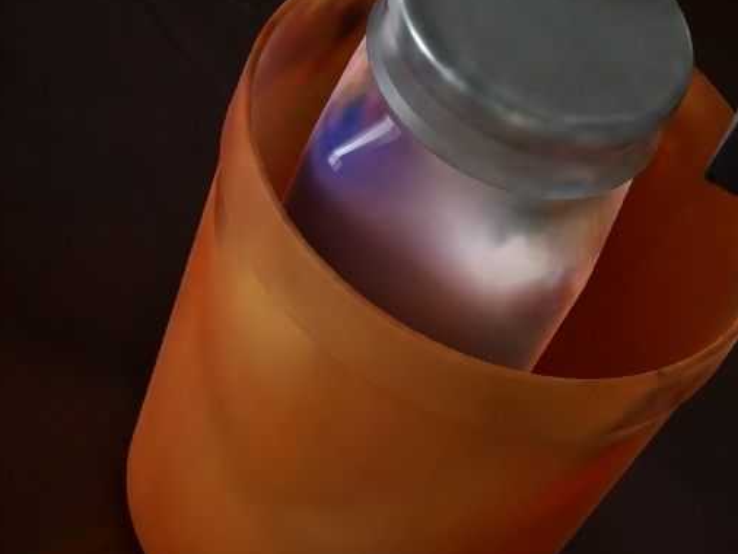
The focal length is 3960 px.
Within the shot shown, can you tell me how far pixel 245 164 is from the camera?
0.519 m

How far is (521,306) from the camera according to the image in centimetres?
52.3

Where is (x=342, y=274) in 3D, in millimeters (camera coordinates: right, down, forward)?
(-4, 0, 530)

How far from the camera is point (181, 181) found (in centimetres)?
62.9

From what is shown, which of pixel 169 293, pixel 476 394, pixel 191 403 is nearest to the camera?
pixel 476 394

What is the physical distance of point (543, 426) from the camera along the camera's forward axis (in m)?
0.516

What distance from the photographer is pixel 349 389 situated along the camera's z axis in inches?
20.45

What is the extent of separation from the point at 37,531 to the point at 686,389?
0.344ft

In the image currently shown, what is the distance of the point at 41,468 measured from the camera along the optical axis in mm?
583

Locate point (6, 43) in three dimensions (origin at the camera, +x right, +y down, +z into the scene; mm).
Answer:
(-58, -38, 635)

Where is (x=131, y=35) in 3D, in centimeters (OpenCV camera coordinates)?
(-3.9, -3.9, 64.6)

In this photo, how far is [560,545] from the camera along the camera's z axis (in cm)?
56.1

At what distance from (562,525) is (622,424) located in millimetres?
31

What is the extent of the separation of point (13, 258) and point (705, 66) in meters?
0.142

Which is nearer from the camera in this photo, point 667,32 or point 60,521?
point 667,32

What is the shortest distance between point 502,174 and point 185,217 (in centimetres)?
12.3

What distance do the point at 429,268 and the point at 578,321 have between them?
66 mm

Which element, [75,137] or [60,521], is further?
[75,137]

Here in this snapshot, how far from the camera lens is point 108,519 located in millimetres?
581

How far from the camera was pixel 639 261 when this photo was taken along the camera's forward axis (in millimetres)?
572

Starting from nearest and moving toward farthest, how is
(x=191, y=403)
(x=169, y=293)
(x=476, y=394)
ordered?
1. (x=476, y=394)
2. (x=191, y=403)
3. (x=169, y=293)

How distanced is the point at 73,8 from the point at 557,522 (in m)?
0.146

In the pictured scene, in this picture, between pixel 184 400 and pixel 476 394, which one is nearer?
pixel 476 394
